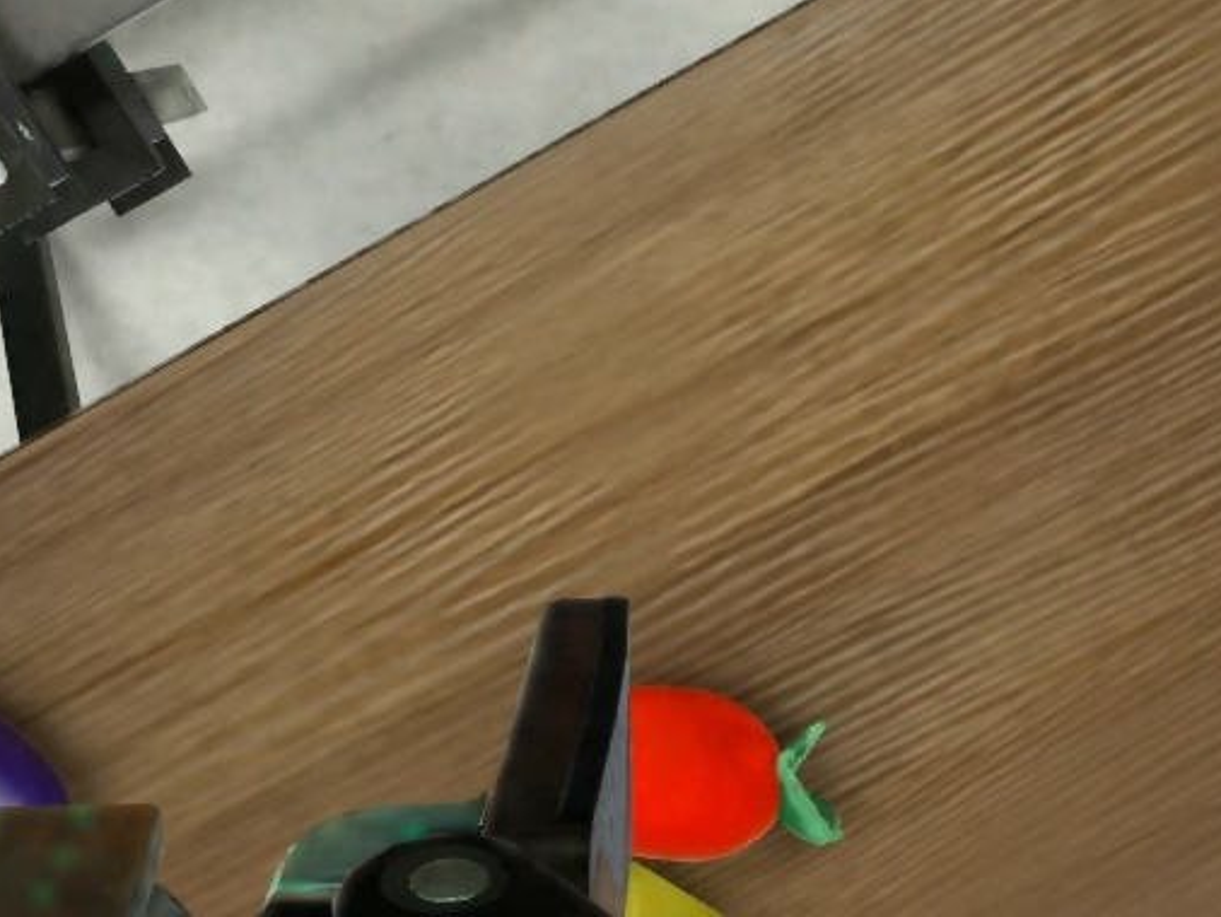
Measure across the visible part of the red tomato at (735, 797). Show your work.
True size ~ 3.6 cm
Edges: (734, 702), (737, 851)
Apparent size = sqrt((737 - 734)**2 + (851 - 702)**2) = 149 px
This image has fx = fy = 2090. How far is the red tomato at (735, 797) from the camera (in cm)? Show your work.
Depth = focal length * true size / apparent size = 2090 * 3.6 / 149 = 50.5 cm
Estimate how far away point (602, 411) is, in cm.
52.5
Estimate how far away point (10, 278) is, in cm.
114.8
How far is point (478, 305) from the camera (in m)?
0.518
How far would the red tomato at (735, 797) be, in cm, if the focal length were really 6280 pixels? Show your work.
Depth = focal length * true size / apparent size = 6280 * 3.6 / 149 = 151.7 cm
